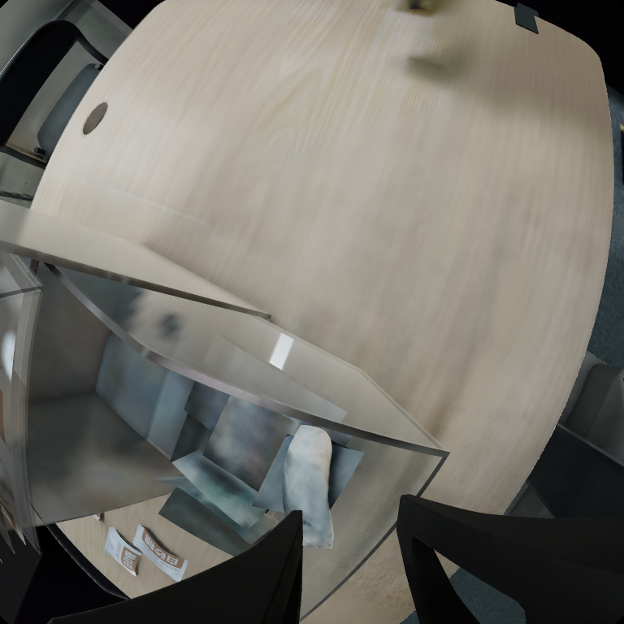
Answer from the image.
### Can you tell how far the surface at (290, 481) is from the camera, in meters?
0.106 m

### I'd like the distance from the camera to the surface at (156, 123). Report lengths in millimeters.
209 mm

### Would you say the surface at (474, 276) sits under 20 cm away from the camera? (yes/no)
Yes

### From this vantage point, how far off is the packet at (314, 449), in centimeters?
10.3 cm

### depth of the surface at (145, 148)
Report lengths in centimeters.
21.0 cm

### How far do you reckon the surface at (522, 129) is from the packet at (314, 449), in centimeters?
22.7 cm

